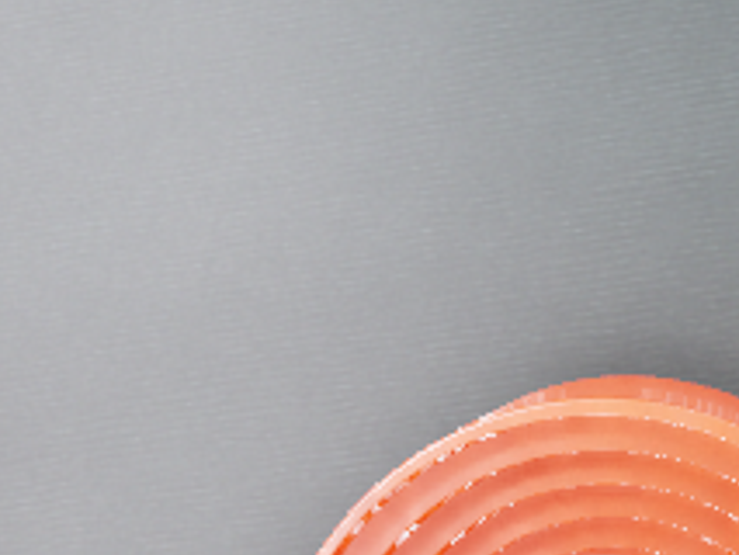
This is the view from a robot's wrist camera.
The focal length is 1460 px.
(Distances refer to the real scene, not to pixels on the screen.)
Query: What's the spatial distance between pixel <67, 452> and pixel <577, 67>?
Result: 11.0 cm
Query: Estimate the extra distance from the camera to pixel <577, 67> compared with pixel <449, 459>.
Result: 4.2 cm
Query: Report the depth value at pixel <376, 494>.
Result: 19.5 cm
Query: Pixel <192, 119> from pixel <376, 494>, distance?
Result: 9.0 cm
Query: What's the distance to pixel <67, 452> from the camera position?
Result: 26.3 cm
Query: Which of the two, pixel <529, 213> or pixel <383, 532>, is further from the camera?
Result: pixel <529, 213>
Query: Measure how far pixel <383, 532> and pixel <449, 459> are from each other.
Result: 1.3 cm
